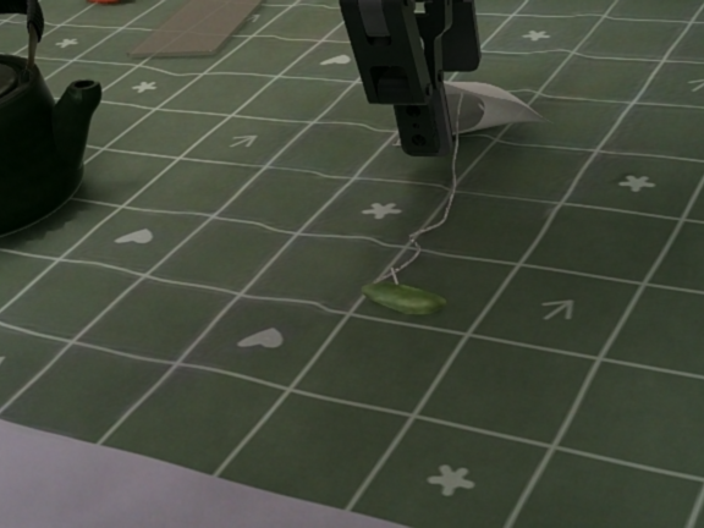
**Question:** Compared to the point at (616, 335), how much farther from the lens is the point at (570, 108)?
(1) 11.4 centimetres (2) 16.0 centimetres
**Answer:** 2

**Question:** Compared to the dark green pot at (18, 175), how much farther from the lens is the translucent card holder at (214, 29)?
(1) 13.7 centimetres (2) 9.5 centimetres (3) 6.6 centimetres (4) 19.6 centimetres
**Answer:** 4

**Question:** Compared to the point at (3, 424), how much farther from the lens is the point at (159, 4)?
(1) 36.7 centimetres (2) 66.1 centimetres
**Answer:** 1

